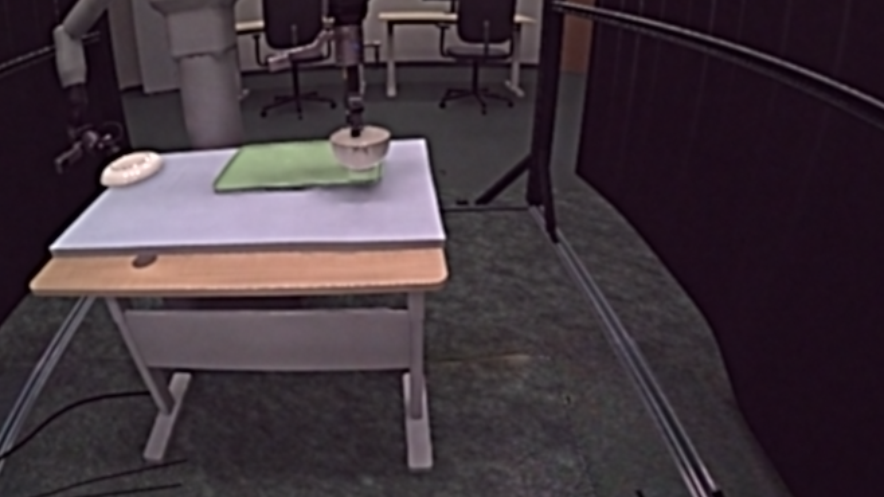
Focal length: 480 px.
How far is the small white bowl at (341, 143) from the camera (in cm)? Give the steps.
Actual size ~ 10.4 cm
Edges: (331, 149), (387, 149)
Size in pixels = 387 - 331 = 56 px
Depth = focal length * actual size / size in pixels = 480 * 10.4 / 56 = 89.1 cm
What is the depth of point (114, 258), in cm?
77.3
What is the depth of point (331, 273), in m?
0.75
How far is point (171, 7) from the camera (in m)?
1.03
